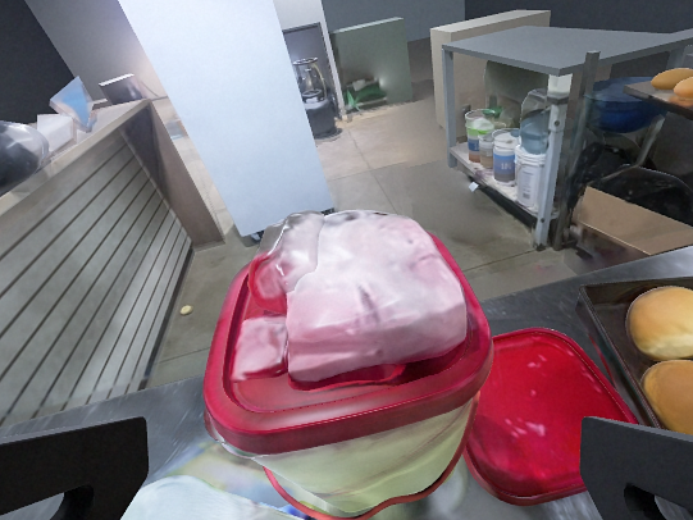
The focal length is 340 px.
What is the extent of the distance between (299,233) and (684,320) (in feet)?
1.29

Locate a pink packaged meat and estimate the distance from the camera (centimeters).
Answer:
[400, 286], 19.0 centimeters

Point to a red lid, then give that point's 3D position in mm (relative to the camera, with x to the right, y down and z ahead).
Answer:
(373, 407), at (15, 74, 170)

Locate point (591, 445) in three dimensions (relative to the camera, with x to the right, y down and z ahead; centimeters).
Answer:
(5.3, 4.0, 6.8)

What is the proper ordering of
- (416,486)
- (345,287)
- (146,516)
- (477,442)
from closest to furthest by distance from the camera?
(345,287), (146,516), (416,486), (477,442)

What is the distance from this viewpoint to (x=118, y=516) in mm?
76

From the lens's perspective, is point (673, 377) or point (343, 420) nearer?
point (343, 420)

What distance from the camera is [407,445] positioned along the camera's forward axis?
0.23 m

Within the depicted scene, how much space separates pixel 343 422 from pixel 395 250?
10.4cm

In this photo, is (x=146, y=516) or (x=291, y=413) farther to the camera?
(x=146, y=516)

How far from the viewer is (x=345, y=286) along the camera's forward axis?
0.682 feet

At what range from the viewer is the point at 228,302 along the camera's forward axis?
0.845 feet

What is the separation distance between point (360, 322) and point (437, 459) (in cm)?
16.3

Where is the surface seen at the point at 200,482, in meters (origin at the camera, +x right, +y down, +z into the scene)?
(-0.111, 0.176, 0.286)

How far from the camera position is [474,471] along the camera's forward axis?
12.47 inches

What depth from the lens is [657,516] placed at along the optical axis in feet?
0.18

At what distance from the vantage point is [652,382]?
299 mm

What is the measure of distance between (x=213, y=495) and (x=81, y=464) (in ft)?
0.80

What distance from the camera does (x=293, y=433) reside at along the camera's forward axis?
0.17 m
